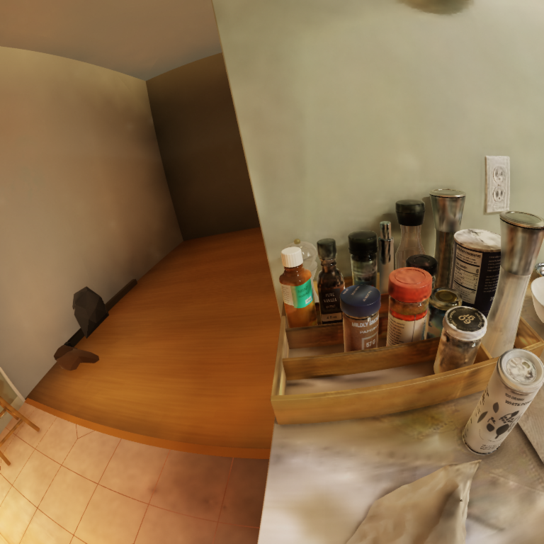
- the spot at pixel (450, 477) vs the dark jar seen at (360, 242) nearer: the spot at pixel (450, 477)
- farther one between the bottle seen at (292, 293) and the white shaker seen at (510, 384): the bottle
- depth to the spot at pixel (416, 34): 0.272 meters
